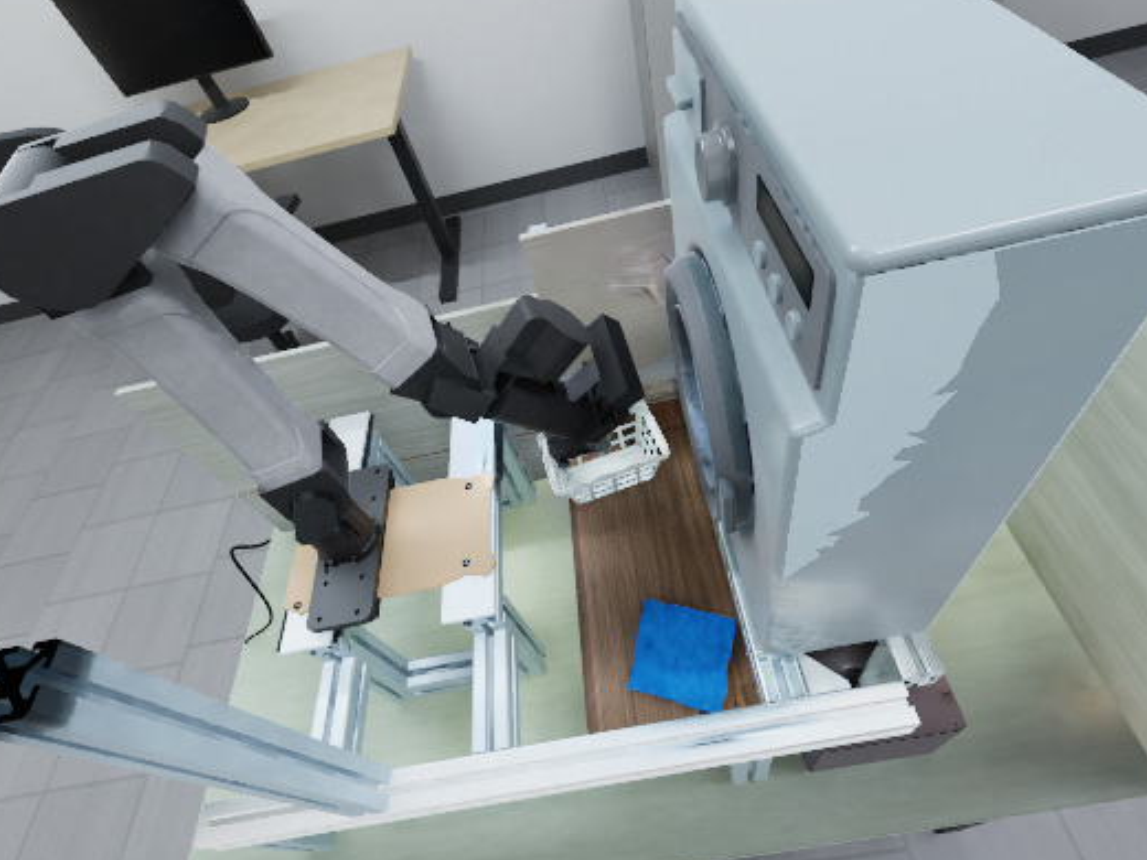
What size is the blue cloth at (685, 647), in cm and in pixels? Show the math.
Physical size ≈ 10.1 cm
Edge pixels: (673, 701), (694, 608)
Apparent size = sqrt((694 - 673)^2 + (701 - 608)^2) = 95 px
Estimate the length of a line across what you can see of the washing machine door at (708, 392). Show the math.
Physical size ≈ 22.6 cm
Edge pixels: (681, 253), (736, 529)
Apparent size = sqrt((736 - 681)^2 + (529 - 253)^2) = 281 px
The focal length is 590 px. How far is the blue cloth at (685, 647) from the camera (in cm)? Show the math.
Distance from the camera = focal length * physical size / apparent size = 590 * 10.1 / 95 = 62.7 cm
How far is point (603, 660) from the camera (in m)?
0.64
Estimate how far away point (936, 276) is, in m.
0.23
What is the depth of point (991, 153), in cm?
23.7
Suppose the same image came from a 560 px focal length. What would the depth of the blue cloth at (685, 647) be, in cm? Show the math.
Distance from the camera = focal length * physical size / apparent size = 560 * 10.1 / 95 = 59.5 cm
